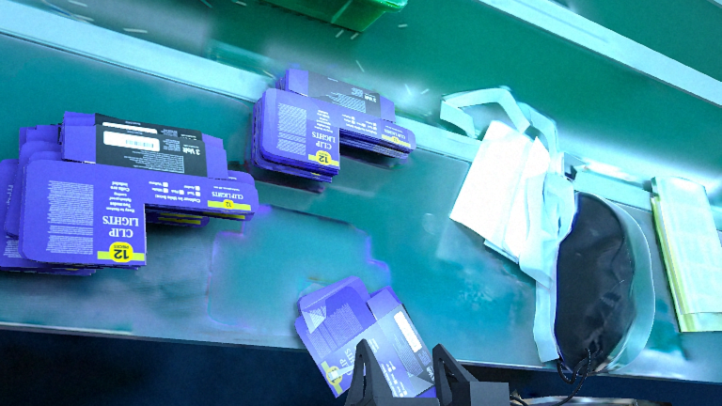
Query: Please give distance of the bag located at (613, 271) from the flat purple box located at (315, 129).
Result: 47.2 cm.
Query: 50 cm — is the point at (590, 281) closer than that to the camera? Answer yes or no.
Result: No.
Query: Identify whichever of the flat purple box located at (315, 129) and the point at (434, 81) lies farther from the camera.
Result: The point at (434, 81).
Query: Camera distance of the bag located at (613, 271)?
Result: 86.3 cm.
